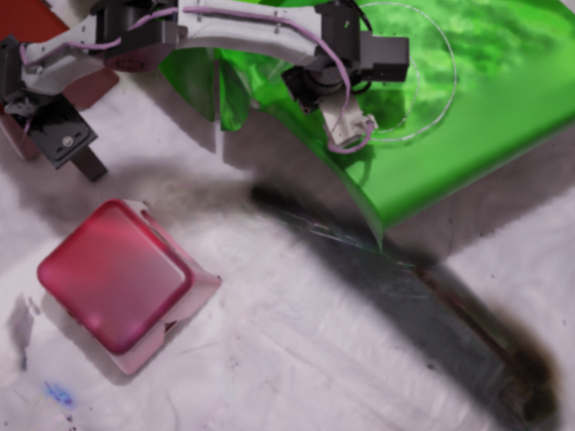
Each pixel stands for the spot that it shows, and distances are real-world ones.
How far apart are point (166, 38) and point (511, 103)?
0.626m

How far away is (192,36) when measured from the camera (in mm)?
1074

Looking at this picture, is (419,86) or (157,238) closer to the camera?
(419,86)

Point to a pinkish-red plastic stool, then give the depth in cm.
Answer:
(128, 291), 165.8 cm

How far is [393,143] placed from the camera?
4.742ft

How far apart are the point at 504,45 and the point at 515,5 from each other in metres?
0.068

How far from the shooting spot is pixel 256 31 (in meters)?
1.104

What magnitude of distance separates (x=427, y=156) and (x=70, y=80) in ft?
1.769

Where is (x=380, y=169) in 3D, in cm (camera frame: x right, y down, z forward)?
(14.0, -6.9, 143.9)

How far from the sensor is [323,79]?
1.206 meters

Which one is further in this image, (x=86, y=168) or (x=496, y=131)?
(x=86, y=168)

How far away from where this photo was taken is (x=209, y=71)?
161.2cm

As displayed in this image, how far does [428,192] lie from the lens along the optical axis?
1.443m

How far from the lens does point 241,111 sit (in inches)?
63.01

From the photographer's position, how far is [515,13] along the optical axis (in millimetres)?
1479

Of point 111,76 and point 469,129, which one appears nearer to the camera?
point 469,129

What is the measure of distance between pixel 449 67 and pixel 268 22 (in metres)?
0.446

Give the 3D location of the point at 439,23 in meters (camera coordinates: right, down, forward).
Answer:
(0.236, -0.298, 1.475)
